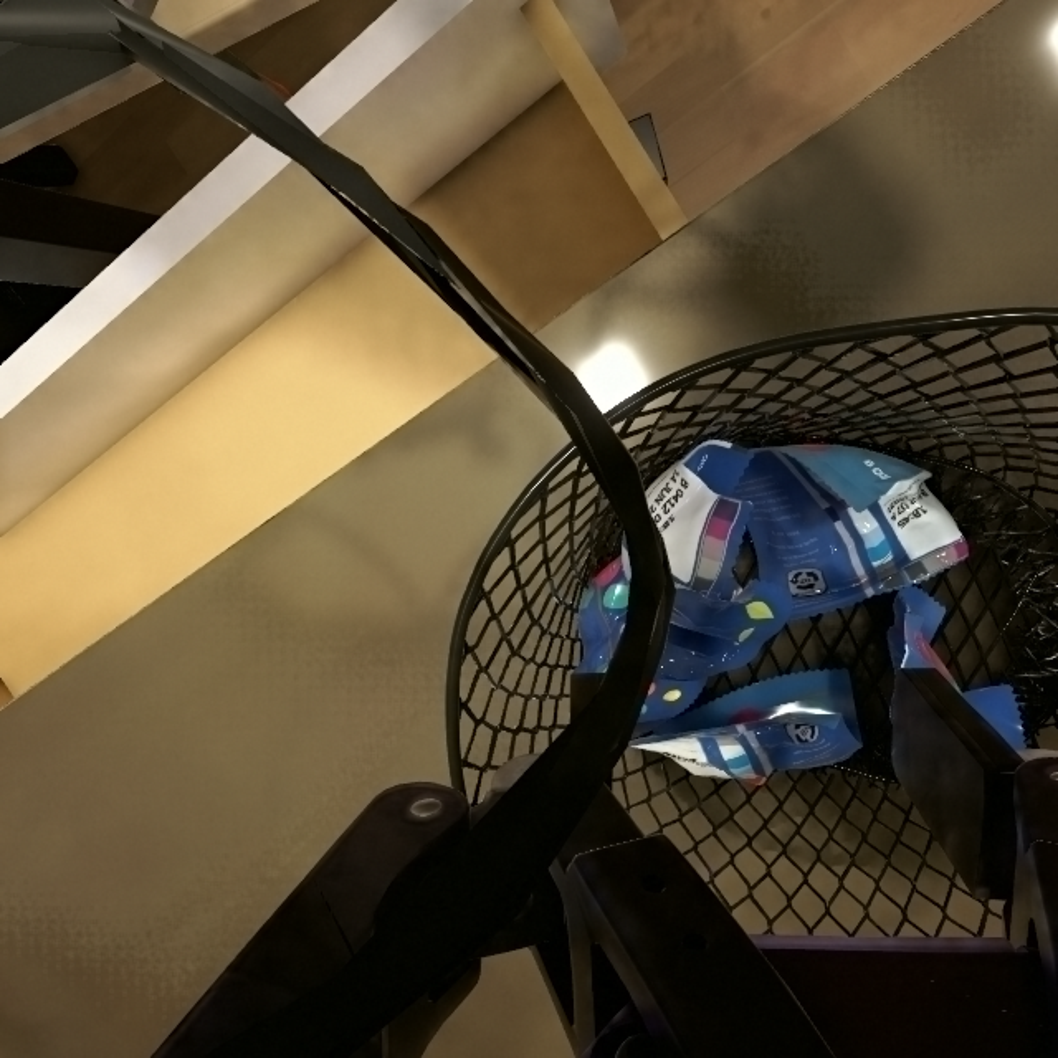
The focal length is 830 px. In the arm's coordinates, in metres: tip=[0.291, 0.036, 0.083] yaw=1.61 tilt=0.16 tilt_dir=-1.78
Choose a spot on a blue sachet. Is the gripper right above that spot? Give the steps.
Blue sachet: pixel (802, 734)
Spot straight below the gripper: (741, 631)
Offset right in the picture ≈ 0.018 m
Offset up in the picture ≈ -0.044 m
Picture right, in the arm's axes = (cos(yaw), sin(yaw)) = (cos(1.61), sin(1.61)) = (-0.039, 0.999)
Picture up, in the arm's axes = (-sin(yaw), cos(yaw)) = (-0.999, -0.039)
Move = offset right × picture right + offset up × picture up = 0.018 × (-0.039, 0.999) + (-0.044) × (-0.999, -0.039) = (0.043, 0.020) m
Target = tip + move = (0.291, 0.036) + (0.043, 0.020) = (0.334, 0.056) m
Length of the move = √(0.043² + 0.020²) = 0.047 m
Lined up (within 0.02 m)? 0.047 ≥ 0.02, so no
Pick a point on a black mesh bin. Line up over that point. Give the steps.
Black mesh bin: pixel (787, 343)
Spot straight below the gripper: (741, 631)
Offset right in the picture ≈ 0.009 m
Offset up in the picture ≈ 0.070 m
Picture right, in the arm's axes = (cos(yaw), sin(yaw)) = (cos(1.61), sin(1.61)) = (-0.039, 0.999)
Picture up, in the arm's axes = (-sin(yaw), cos(yaw)) = (-0.999, -0.039)
Move = offset right × picture right + offset up × picture up = 0.009 × (-0.039, 0.999) + 0.070 × (-0.999, -0.039) = (-0.070, 0.006) m
Target = tip + move = (0.291, 0.036) + (-0.070, 0.006) = (0.221, 0.042) m
Length of the move = √((-0.070)² + 0.006²) = 0.070 m
Lined up before moving (within 0.02 m)? 0.070 ≥ 0.02, so no
